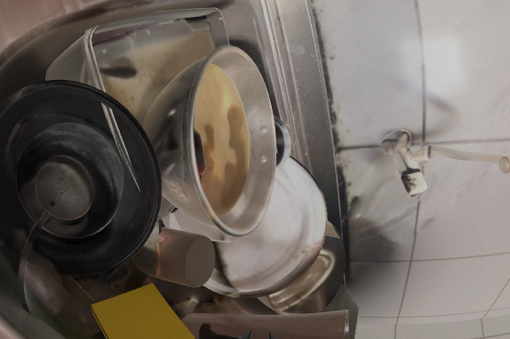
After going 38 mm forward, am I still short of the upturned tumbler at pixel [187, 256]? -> Yes
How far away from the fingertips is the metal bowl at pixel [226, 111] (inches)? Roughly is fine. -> I'd put it at 8 in.
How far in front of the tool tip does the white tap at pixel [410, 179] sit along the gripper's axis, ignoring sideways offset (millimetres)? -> Roughly 222 mm ahead of the tips.
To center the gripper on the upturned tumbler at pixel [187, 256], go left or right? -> Left, as far as I can tell.
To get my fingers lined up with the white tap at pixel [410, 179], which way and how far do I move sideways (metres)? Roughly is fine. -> About 0.23 m right.
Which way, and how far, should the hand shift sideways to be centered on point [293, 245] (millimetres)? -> It's 37 mm right.
